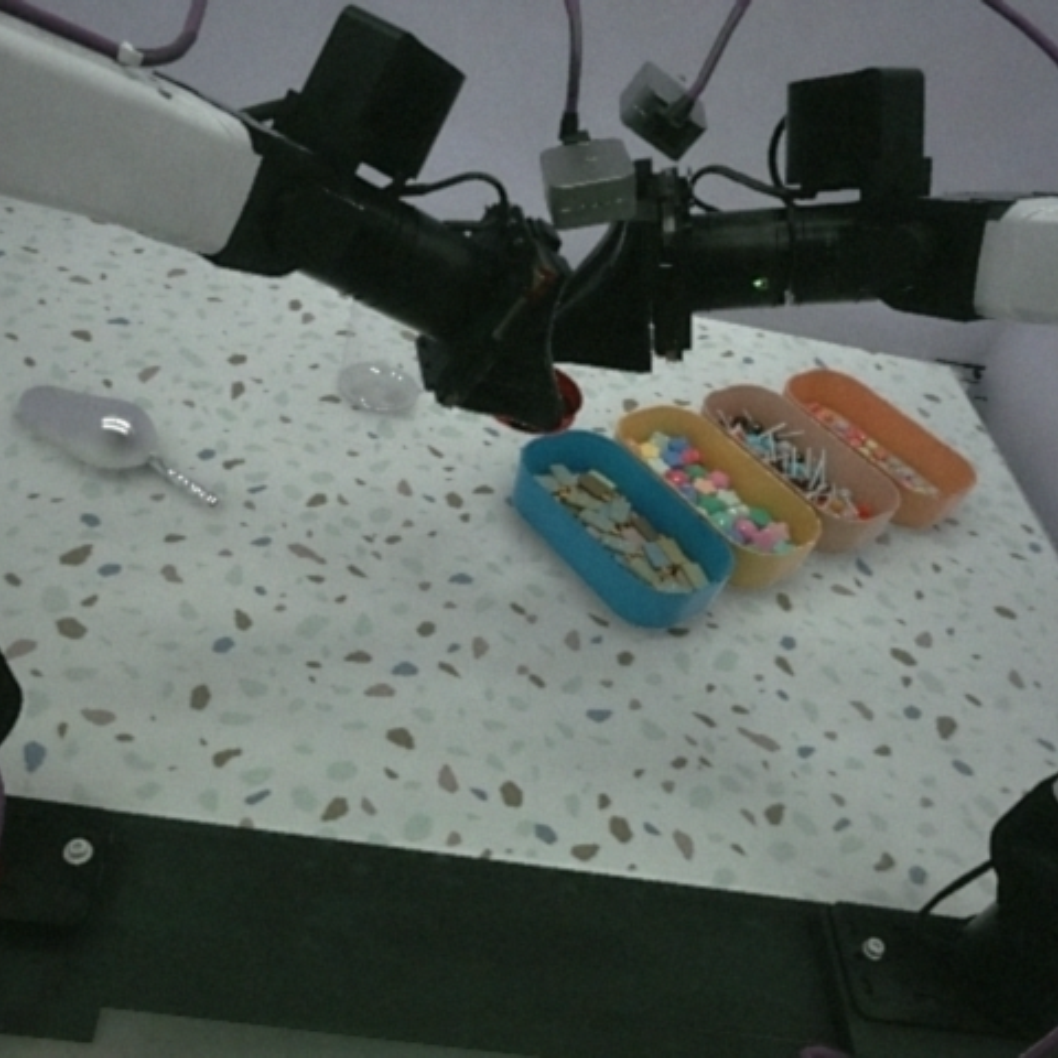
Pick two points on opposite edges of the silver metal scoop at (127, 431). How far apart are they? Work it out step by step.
Actual size ~ 5.0 cm
Edges: (115, 469), (137, 405)
Size in the image = sqrt((137 - 115)**2 + (469 - 405)**2) = 68 px
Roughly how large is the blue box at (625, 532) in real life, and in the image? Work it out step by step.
Actual size ~ 19.7 cm
Edges: (531, 438), (703, 610)
Size in the image = sqrt((703 - 531)**2 + (610 - 438)**2) = 243 px
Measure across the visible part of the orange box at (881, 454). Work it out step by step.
Actual size ~ 19.5 cm
Edges: (788, 379), (953, 511)
Size in the image = sqrt((953 - 788)**2 + (511 - 379)**2) = 211 px
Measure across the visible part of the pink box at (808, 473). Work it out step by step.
Actual size ~ 19.6 cm
Edges: (723, 388), (872, 537)
Size in the image = sqrt((872 - 723)**2 + (537 - 388)**2) = 211 px
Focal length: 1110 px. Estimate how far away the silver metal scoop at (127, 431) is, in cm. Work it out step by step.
Depth = focal length * actual size / size in the image = 1110 * 5.0 / 68 = 81.6 cm
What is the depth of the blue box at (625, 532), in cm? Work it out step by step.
Depth = focal length * actual size / size in the image = 1110 * 19.7 / 243 = 90.0 cm
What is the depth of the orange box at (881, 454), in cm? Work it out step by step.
Depth = focal length * actual size / size in the image = 1110 * 19.5 / 211 = 102.6 cm
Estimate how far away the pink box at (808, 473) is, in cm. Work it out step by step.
Depth = focal length * actual size / size in the image = 1110 * 19.6 / 211 = 103.1 cm
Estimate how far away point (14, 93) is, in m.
0.350
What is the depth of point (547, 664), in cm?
77.7
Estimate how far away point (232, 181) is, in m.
0.439
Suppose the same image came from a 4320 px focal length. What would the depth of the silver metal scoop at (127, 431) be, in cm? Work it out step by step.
Depth = focal length * actual size / size in the image = 4320 * 5.0 / 68 = 317.6 cm
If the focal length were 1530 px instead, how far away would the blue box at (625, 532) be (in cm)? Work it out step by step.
Depth = focal length * actual size / size in the image = 1530 * 19.7 / 243 = 124.0 cm
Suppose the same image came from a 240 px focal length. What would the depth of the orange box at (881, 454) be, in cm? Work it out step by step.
Depth = focal length * actual size / size in the image = 240 * 19.5 / 211 = 22.2 cm
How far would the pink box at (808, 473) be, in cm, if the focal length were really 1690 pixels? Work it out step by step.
Depth = focal length * actual size / size in the image = 1690 * 19.6 / 211 = 157.0 cm
